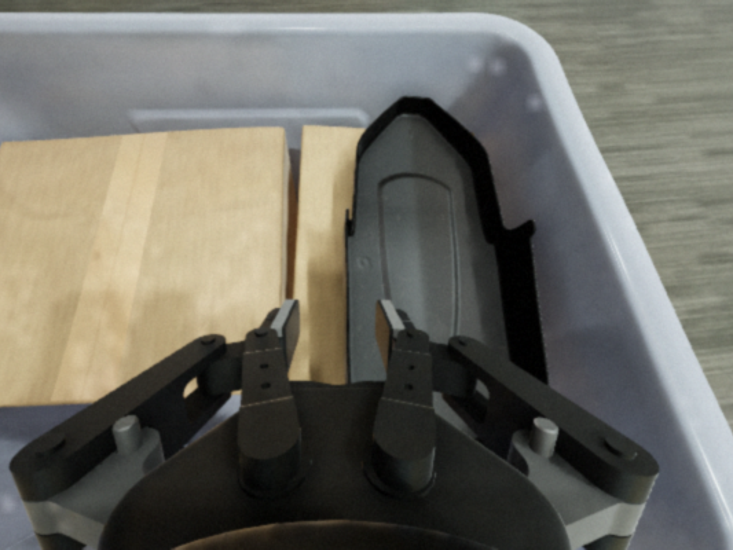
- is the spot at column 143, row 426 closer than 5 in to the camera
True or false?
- True
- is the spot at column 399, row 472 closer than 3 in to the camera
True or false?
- True
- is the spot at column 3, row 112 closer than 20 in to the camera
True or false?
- True
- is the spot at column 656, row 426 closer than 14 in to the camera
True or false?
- True
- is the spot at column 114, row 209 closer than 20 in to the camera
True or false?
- True
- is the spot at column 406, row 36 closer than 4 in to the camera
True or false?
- False
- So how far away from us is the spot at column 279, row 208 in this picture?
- 10.1 in
